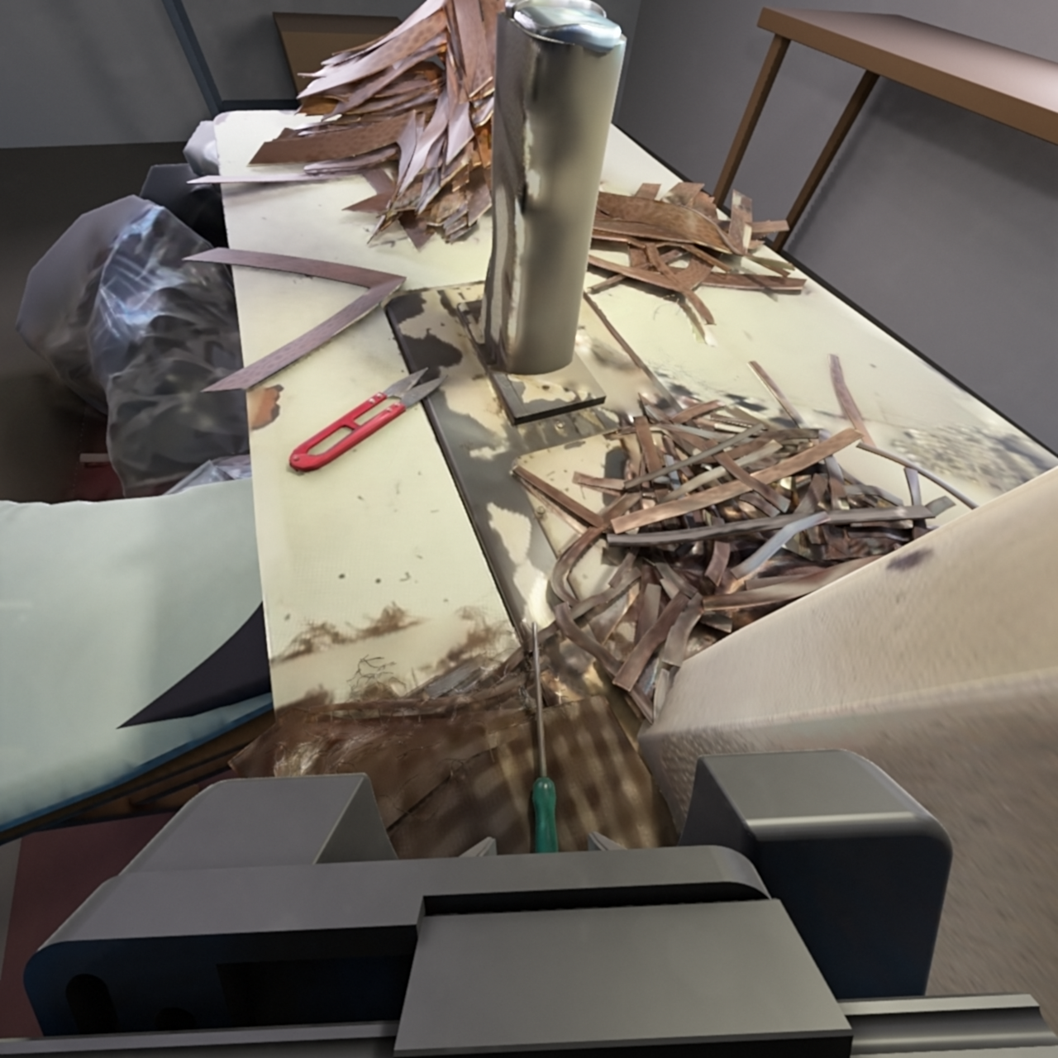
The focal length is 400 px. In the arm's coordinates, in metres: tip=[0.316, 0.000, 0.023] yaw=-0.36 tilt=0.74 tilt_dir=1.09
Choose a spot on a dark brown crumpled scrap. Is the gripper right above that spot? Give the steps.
Dark brown crumpled scrap: at (424, 744)
Spot straight below the gripper: (533, 834)
Gap right in the image: about -0.047 m
Gap up in the image: about 0.034 m
Image right, in the arm's axes = (cos(yaw), sin(yaw)) = (cos(-0.36), sin(-0.36)) = (0.936, -0.352)
Image up, in the arm's axes = (-sin(yaw), cos(yaw)) = (0.352, 0.936)
Move = gap right * image right + gap up * image up = -0.047 * (0.936, -0.352) + 0.034 * (0.352, 0.936) = (-0.032, 0.048) m
Target = tip + move = (0.316, 0.000) + (-0.032, 0.048) = (0.284, 0.048) m
Length of the move = sqrt((-0.032)^2 + 0.048^2) = 0.058 m
Lined up (within 0.02 m)? 0.058 >= 0.02, so no
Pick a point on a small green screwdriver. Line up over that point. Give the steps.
Small green screwdriver: at (548, 833)
Spot straight below the gripper: (533, 834)
Gap right in the image: about 0.004 m
Gap up in the image: about 0.001 m
Image right, in the arm's axes = (cos(yaw), sin(yaw)) = (cos(-0.36), sin(-0.36)) = (0.936, -0.352)
Image up, in the arm's axes = (-sin(yaw), cos(yaw)) = (0.352, 0.936)
Move = gap right * image right + gap up * image up = 0.004 * (0.936, -0.352) + 0.001 * (0.352, 0.936) = (0.004, 0.000) m
Target = tip + move = (0.316, 0.000) + (0.004, 0.000) = (0.320, 0.000) m
Length of the move = sqrt(0.004^2 + 0.000^2) = 0.004 m
Already lined up (within 0.02 m)? 0.004 < 0.02, so yes
